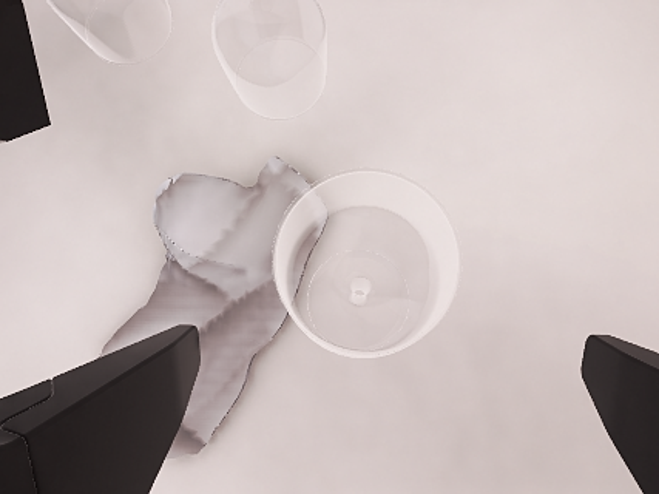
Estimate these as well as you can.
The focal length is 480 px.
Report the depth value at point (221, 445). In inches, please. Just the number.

9.7

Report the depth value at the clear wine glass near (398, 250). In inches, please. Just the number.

7.5

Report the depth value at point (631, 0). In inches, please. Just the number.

11.3

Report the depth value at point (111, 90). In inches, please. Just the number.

11.4

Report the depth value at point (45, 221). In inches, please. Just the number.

10.8

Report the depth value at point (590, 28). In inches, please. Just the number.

11.2

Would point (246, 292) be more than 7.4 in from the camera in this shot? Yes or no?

Yes.

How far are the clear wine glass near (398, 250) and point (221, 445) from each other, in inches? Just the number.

5.6

